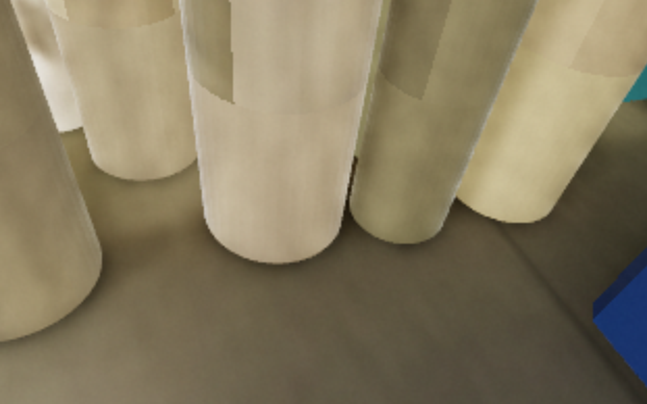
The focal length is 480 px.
Question: Who's farther from the camera here, the spot at (105, 384) or the spot at (236, 225)?
Answer: spot at (236, 225)

Question: I'd like to know how much farther the spot at (82, 138) is than the spot at (90, 288) from where the camera is. (Unit: inches)
Answer: 4.5

Question: Estimate the distance between the camera and the spot at (433, 257). (Unit: inches)
Answer: 14.9

Question: Checking: how far is the spot at (589, 394) from my camera right now, in inches?
Answer: 11.9

